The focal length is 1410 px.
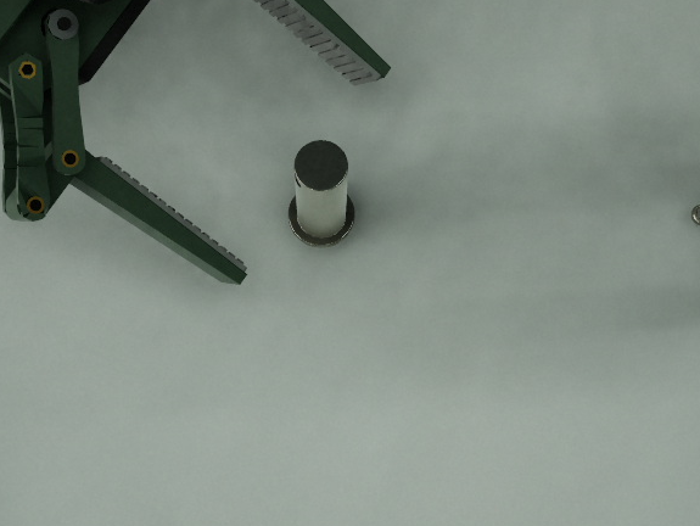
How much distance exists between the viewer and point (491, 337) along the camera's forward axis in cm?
55.7

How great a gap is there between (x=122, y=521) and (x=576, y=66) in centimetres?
26.0

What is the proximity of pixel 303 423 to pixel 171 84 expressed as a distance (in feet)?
0.495

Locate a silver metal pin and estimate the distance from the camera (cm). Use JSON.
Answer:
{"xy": [324, 189], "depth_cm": 50.3}

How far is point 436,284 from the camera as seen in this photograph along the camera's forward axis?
1.845 feet

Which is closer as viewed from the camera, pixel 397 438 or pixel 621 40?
pixel 397 438

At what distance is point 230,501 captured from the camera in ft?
1.770

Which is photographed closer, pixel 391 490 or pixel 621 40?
pixel 391 490

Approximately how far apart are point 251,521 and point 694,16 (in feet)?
0.912

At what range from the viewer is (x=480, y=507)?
54.1 centimetres

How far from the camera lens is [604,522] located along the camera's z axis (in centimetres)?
54.0

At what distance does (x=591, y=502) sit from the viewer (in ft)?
1.778

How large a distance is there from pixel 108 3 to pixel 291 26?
7.7 centimetres

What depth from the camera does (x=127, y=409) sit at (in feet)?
1.797

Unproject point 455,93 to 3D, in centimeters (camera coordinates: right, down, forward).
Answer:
(4.4, -7.0, 58.3)

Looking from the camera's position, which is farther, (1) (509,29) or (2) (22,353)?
(1) (509,29)

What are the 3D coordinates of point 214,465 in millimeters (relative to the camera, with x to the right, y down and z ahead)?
(-52, 78, 543)

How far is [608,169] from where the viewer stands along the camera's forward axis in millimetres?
575
